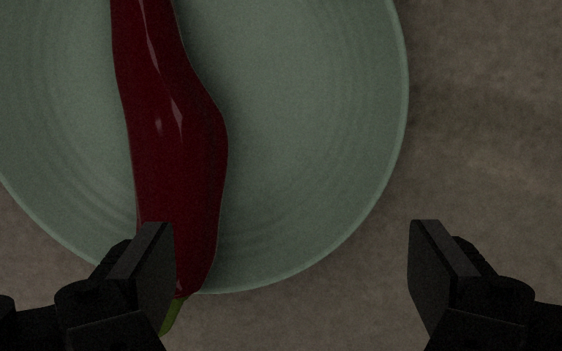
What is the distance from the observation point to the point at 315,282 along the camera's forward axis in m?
0.294

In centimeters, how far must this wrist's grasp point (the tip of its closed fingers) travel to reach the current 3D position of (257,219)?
11.9

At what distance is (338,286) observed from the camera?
29.3cm

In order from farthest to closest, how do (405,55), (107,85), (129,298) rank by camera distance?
(107,85) → (405,55) → (129,298)

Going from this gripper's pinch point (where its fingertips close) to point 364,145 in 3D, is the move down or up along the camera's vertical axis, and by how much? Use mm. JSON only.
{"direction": "up", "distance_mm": 35}

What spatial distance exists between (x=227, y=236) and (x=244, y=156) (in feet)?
0.138

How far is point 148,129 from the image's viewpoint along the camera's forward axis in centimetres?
22.6

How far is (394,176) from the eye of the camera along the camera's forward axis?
265mm

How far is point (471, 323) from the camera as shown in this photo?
0.283ft

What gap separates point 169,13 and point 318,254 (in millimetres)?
123

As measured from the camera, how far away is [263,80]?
0.250 meters

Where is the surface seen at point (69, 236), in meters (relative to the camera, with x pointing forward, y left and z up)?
(0.267, 0.104, -0.030)

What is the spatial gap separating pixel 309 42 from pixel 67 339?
180 mm

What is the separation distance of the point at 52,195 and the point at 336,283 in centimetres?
15.2

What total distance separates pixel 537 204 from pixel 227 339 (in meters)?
0.183

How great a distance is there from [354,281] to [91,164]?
0.488ft

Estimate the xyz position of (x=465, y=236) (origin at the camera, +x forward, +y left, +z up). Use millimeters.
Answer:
(272, -92, -30)

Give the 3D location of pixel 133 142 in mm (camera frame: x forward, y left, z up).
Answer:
(235, 63, 14)

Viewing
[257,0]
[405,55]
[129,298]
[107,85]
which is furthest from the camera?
[107,85]

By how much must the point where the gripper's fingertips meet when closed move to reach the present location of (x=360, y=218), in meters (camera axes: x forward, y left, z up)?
(0.086, -0.032, 0.003)

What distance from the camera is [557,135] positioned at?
247mm

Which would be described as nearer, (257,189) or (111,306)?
(111,306)

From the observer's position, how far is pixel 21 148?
0.260 metres

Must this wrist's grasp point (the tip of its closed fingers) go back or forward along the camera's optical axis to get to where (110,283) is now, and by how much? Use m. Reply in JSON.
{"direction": "back", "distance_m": 0.042}

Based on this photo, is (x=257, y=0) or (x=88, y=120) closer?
(x=257, y=0)

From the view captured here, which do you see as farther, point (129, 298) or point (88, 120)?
point (88, 120)

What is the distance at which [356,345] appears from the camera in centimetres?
30.7
